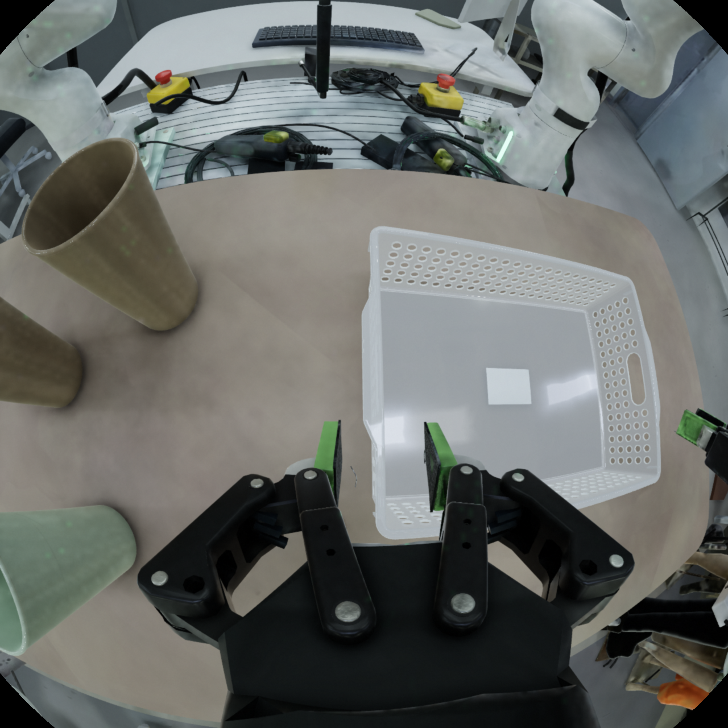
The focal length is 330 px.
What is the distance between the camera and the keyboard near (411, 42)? 0.559m
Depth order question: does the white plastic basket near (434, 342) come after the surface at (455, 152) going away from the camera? nope
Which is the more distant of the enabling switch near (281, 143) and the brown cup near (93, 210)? the enabling switch
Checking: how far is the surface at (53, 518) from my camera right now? 0.134m
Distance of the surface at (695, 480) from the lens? 0.308m
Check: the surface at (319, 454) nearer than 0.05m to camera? nope
